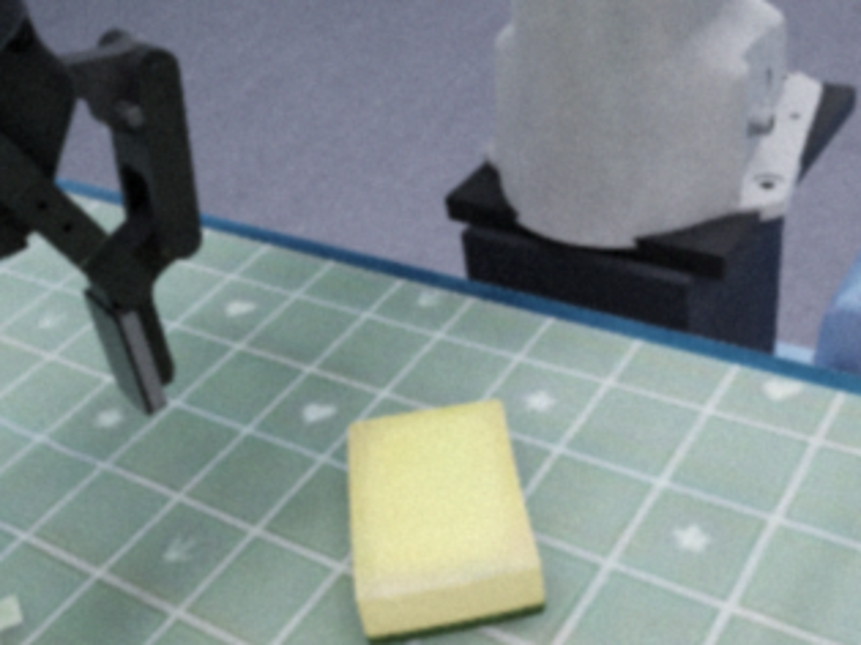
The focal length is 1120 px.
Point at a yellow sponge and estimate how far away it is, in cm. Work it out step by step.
Position in the image: (430, 547)
Opposite edges: (353, 536), (524, 507)
Apparent span = √((524 - 353)² + (536 - 507)²) = 173 px
True span ≈ 6.6 cm
Depth = focal length · true span / apparent span = 1120 · 6.6 / 173 = 42.7 cm
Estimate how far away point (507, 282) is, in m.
0.65
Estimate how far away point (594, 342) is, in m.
0.55
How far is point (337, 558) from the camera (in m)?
0.46
